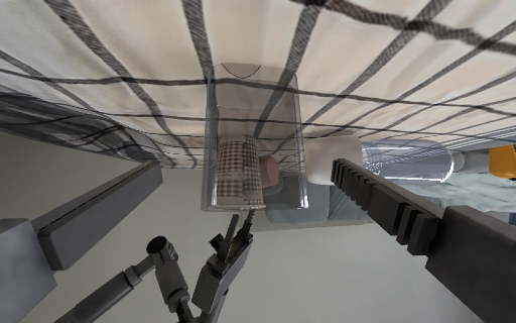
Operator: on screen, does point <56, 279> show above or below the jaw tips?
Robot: In the frame, point <56, 279> is below the jaw tips.
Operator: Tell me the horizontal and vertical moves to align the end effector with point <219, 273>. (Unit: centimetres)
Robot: Shift it 5.6 cm to the left and 25.4 cm down.
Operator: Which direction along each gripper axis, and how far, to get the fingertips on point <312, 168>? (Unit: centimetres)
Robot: Using the gripper's own axes, the move from the fingertips to point <312, 168> is 8.1 cm to the right, 4.2 cm down and 12.0 cm forward.
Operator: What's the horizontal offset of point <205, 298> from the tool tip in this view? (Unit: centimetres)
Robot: About 8.4 cm to the left.
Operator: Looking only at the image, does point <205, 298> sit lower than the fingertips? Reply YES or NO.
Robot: YES.
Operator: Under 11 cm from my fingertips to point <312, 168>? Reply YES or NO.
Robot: NO
